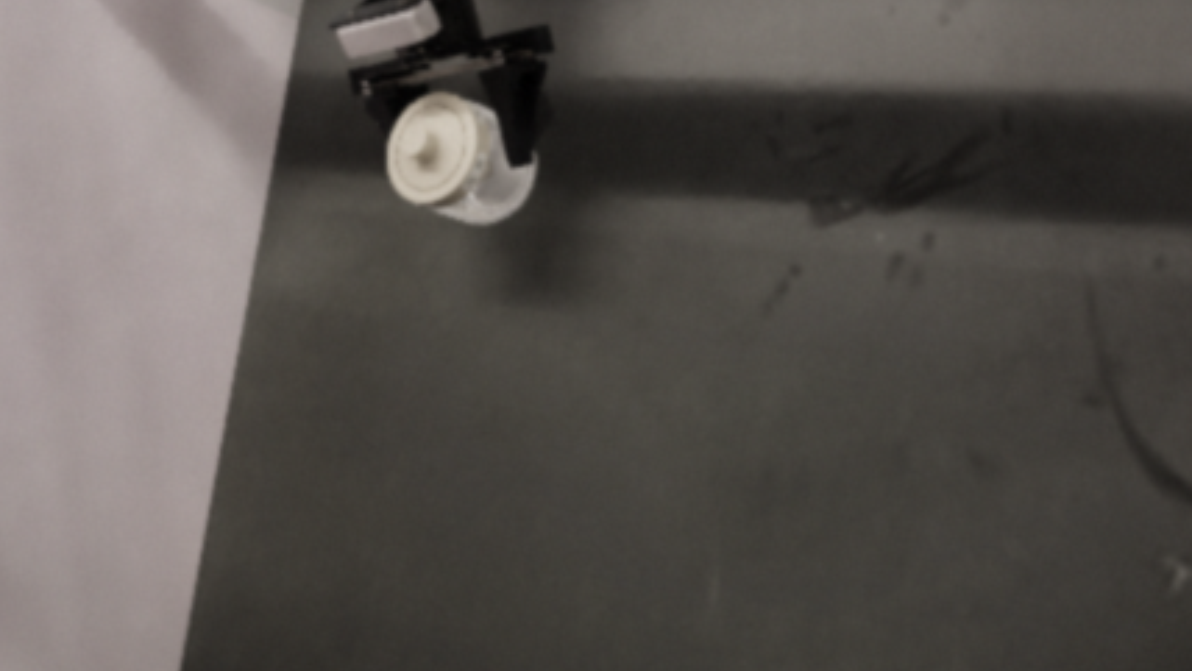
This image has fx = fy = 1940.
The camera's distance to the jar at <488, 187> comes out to 1.33 m.
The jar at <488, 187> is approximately 0.10 m in width.
